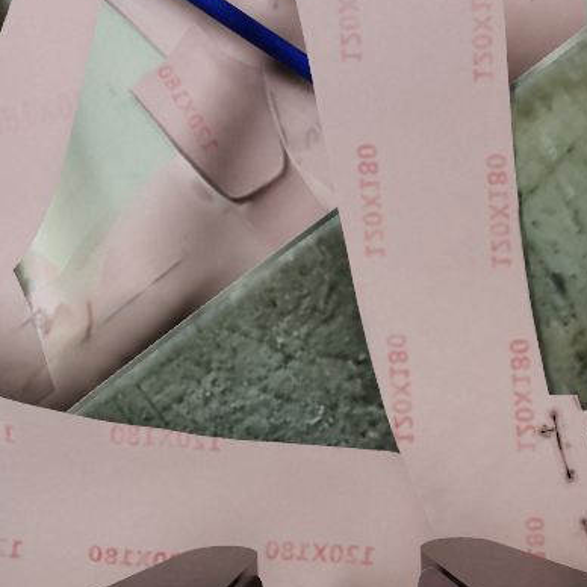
The point at <549, 503> and the blue pen at <285, 49>: which is further from the camera?

blue pen at <285, 49>

Estimate depth: the point at <105, 465>. Give it in cm. No need to be exact.

21

Looking at this photo, what's the depth of the point at <112, 386>, in cm? No need to be exact.

22

How far off is the point at <105, 403> from whoever took this picture, in cm? No need to be exact.

22

depth from camera for the point at <386, 49>
Give it in cm. No need to be exact.

20

Estimate the distance from the camera to the point at <500, 206>. Give it in cm. No need to be exact.

20

Distance of the point at <468, 330> from the lens, in cm? No need to be exact.

20

How far is the point at <549, 503> from the point at <112, 386>, in cm? No need to be exact.

14

